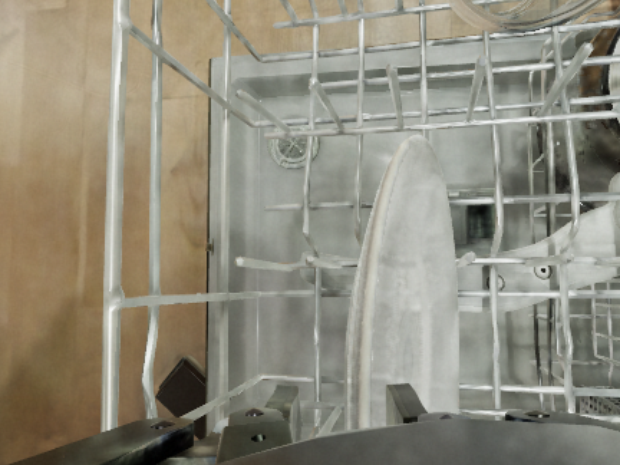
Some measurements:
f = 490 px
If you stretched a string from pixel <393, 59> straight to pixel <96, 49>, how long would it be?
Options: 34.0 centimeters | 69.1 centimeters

69.1 centimeters

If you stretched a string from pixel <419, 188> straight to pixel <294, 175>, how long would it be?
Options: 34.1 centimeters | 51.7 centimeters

51.7 centimeters

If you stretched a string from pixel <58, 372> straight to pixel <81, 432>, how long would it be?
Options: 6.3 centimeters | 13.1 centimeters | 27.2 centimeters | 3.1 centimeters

13.1 centimeters

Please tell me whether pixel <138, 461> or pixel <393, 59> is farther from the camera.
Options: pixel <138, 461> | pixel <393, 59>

pixel <393, 59>

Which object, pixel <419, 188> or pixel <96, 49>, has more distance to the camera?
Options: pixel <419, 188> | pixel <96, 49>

pixel <96, 49>

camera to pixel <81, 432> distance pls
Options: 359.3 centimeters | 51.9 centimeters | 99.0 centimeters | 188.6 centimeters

99.0 centimeters

